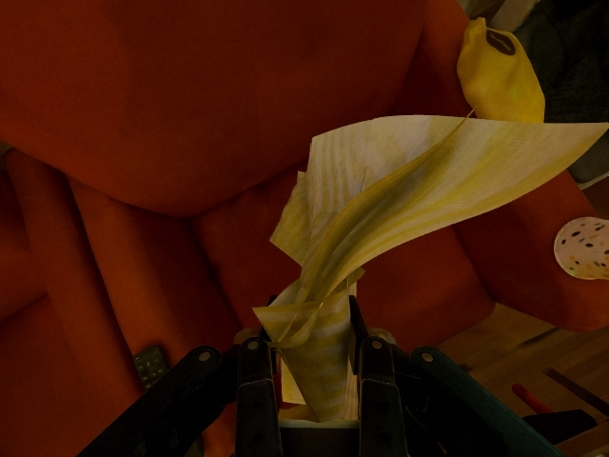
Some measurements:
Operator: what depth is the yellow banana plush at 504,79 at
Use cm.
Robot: 34 centimeters
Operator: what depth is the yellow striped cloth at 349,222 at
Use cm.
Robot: 10 centimeters
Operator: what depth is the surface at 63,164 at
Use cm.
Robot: 33 centimeters
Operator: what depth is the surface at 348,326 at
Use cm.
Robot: 12 centimeters
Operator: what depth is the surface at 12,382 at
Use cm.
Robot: 60 centimeters
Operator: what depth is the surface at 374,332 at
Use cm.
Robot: 12 centimeters
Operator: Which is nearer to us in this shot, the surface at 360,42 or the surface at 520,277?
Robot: the surface at 360,42
